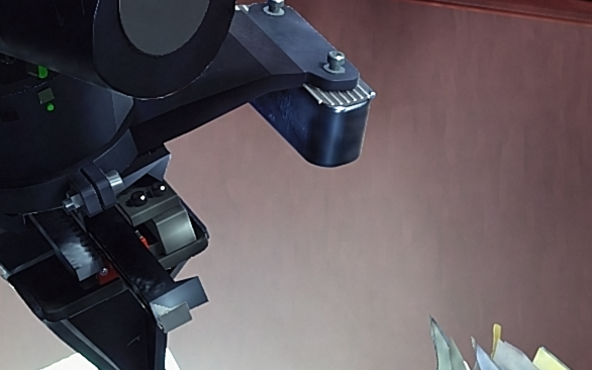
In camera coordinates, point 591,354 has a depth of 1.5 m.
The estimated depth of point 422,288 from the camera is 1.4 m.
The range from the camera to point 77,67 is 0.9 m.
In the real scene, point 422,288 and point 404,62 are separated by 0.1 m, point to point.
Weighing point 22,158 against point 404,62 for camera distance, the nearer is point 22,158.
The estimated depth of point 512,132 from the camera is 1.5 m.
The estimated depth of point 286,95 from the camera is 1.1 m.
